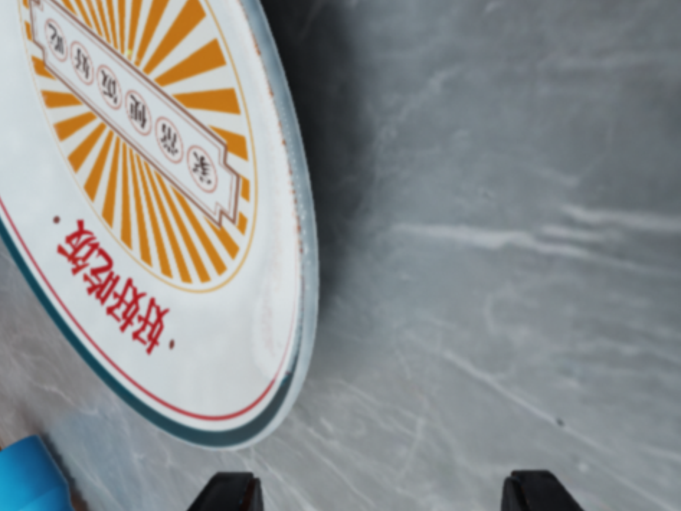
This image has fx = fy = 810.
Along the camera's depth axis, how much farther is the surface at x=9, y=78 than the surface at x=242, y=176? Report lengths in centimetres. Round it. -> 7 cm.
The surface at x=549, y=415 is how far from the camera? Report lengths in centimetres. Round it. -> 15 cm.
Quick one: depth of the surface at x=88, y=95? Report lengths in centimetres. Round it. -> 22 cm.
